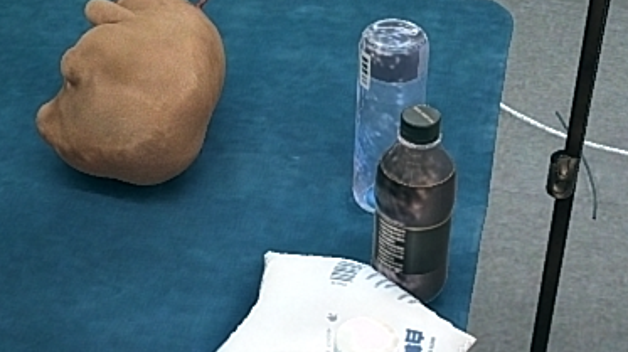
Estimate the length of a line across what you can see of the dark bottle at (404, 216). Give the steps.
Actual span ≈ 6.0 cm
Edge pixels: (373, 214), (451, 220)
Apparent span = √((451 − 373)² + (220 − 214)²) = 78 px
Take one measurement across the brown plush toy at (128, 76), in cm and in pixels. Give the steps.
Actual span ≈ 12.8 cm
Edge pixels: (65, 53), (214, 107)
Apparent span = √((214 − 65)² + (107 − 53)²) = 158 px
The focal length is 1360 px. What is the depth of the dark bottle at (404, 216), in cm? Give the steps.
Distance = focal length × actual span ÷ apparent span = 1360 × 6.0 ÷ 78 = 104.6 cm
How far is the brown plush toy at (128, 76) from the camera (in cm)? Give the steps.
Distance = focal length × actual span ÷ apparent span = 1360 × 12.8 ÷ 158 = 110.2 cm
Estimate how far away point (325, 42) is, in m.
1.377
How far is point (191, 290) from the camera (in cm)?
108.8
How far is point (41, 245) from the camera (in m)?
1.116
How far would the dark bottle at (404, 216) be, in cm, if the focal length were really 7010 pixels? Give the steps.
Distance = focal length × actual span ÷ apparent span = 7010 × 6.0 ÷ 78 = 539.2 cm
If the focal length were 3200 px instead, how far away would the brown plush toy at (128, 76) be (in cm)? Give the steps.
Distance = focal length × actual span ÷ apparent span = 3200 × 12.8 ÷ 158 = 259.2 cm
